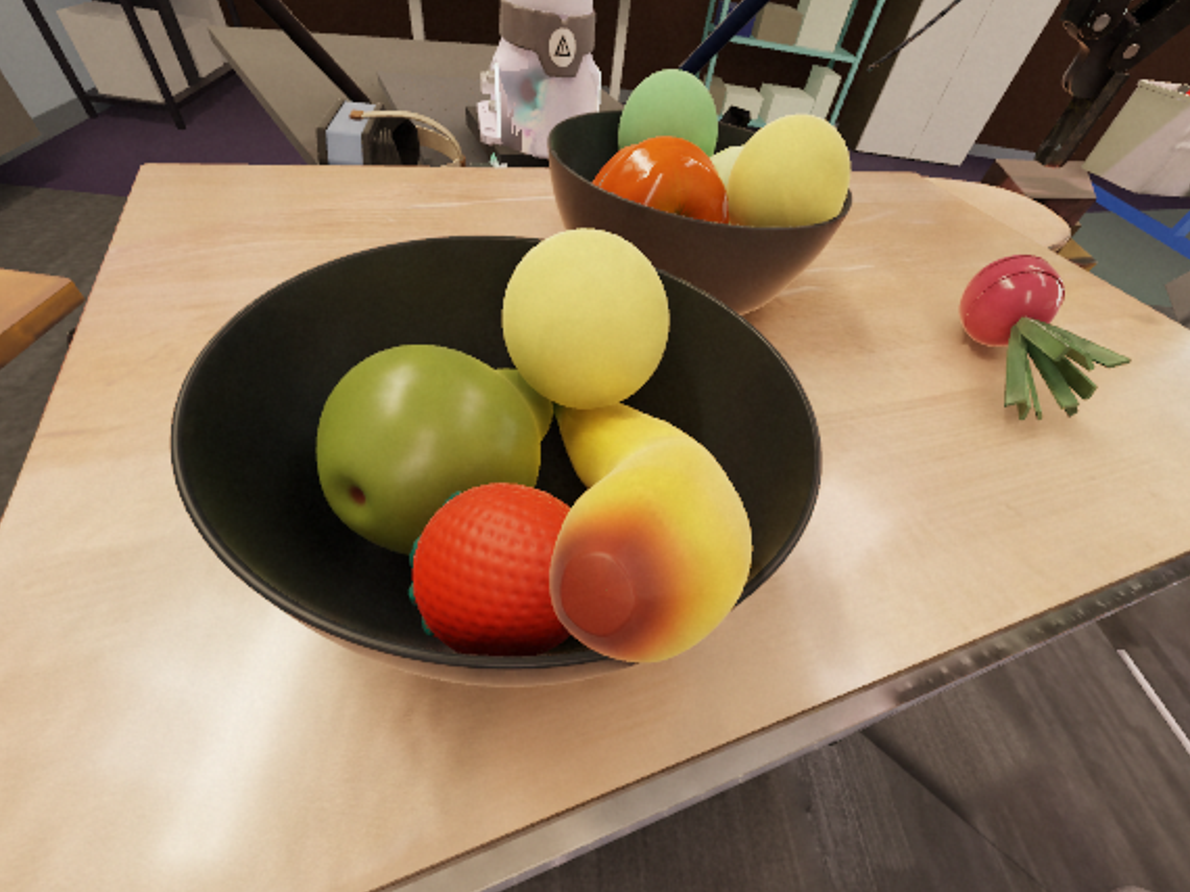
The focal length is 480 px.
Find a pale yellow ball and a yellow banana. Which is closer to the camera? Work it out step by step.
Pale yellow ball: pixel (579, 308), depth ~ 14.7 cm
Yellow banana: pixel (681, 544), depth ~ 5.3 cm
Comparison: 5.3 < 14.7
Closer: yellow banana
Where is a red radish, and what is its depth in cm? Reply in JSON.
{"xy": [1021, 310], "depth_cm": 28.2}
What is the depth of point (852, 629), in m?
0.18
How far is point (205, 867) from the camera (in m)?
0.12
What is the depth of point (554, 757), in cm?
13.9
